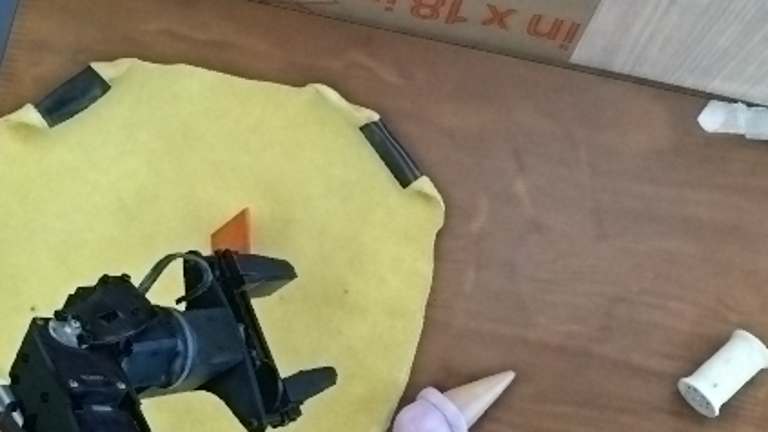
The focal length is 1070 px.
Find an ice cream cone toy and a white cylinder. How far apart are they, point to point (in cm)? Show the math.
Ice cream cone toy: pixel (423, 427), depth ≈ 63.6 cm
White cylinder: pixel (723, 367), depth ≈ 65.8 cm
Offset in the image plane ≈ 18.9 cm
Depth offset = 65.8 − 63.6 = 2.2 cm
Straight-line distance = √(offset in the image plane² + depth offset²) = √(18.9² + 2.2²) = 19.0 cm
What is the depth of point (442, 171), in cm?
70.8
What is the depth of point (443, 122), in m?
0.71
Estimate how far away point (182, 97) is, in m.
0.71
